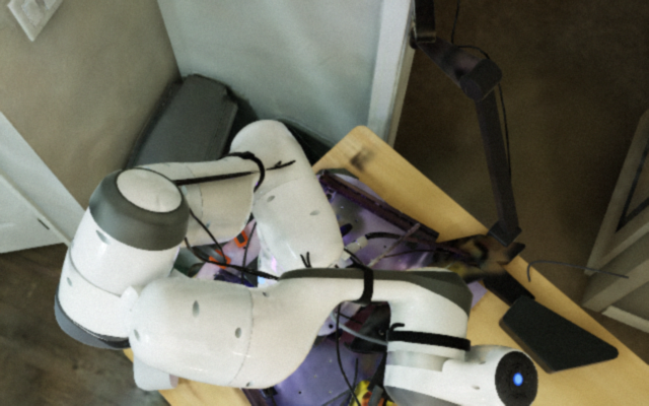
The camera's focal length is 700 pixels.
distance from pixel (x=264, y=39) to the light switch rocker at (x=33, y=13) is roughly 0.60 m
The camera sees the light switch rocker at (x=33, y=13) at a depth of 1.37 m.
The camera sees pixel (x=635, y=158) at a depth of 2.52 m.
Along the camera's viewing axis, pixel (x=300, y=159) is 1.02 m out.
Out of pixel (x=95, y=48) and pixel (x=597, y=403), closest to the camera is pixel (x=597, y=403).
